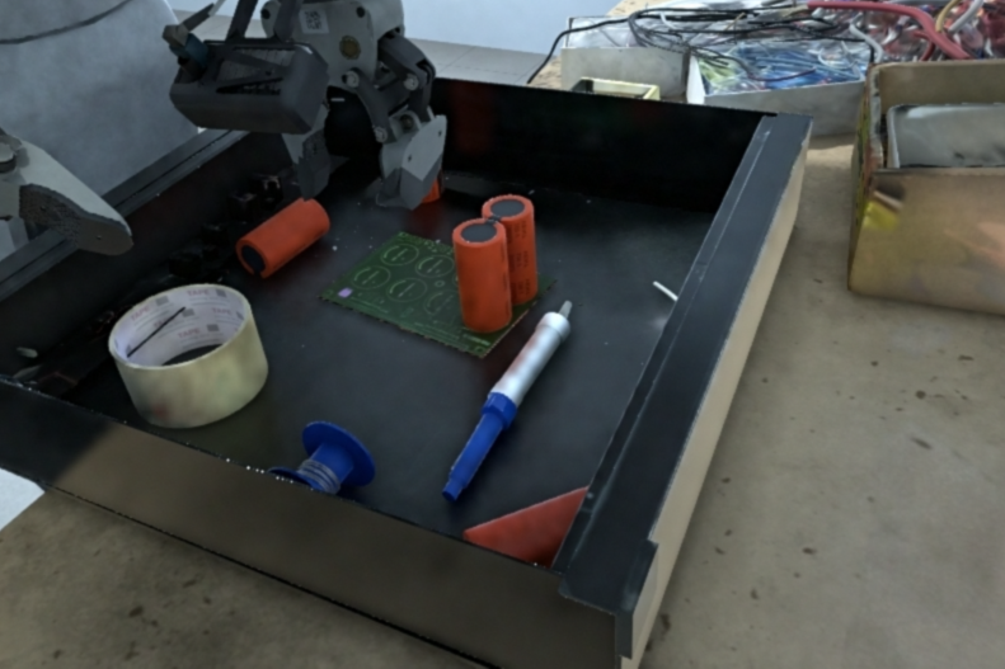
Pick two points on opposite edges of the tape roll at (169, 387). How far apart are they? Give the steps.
Actual size ≈ 8.5 cm
Edges: (123, 378), (257, 333)
Apparent size = √((257 - 123)² + (378 - 333)²) = 141 px
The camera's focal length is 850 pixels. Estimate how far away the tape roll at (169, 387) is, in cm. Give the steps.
Distance from the camera = focal length × actual size / apparent size = 850 × 8.5 / 141 = 51.2 cm
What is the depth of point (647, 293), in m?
0.611
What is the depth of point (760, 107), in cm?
77.0
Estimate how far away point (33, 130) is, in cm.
67.3
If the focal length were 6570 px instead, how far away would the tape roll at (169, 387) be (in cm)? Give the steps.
Distance from the camera = focal length × actual size / apparent size = 6570 × 8.5 / 141 = 396.1 cm
